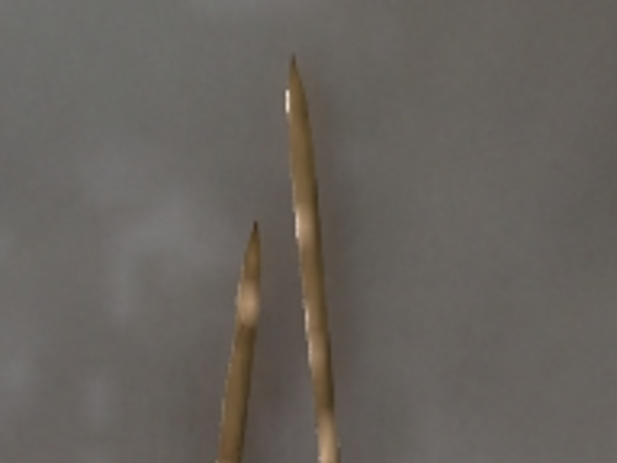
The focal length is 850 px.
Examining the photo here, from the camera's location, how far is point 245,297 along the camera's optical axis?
3.41 inches

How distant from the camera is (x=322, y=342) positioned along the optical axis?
3.48 inches

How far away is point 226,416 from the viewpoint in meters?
0.09

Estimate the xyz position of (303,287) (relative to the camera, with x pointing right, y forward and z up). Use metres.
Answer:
(0.000, 0.086, -0.006)

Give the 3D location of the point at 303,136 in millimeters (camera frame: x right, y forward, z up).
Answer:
(0, 78, 8)

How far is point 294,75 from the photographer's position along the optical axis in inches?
3.00

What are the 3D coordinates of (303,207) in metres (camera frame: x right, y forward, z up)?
(0.000, 0.081, 0.002)

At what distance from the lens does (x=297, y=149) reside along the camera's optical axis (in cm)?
7.9

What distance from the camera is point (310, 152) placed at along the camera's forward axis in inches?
3.11

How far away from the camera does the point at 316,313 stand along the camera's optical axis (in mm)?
87

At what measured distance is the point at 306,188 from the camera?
0.263 ft

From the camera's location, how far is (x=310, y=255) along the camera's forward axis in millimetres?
83
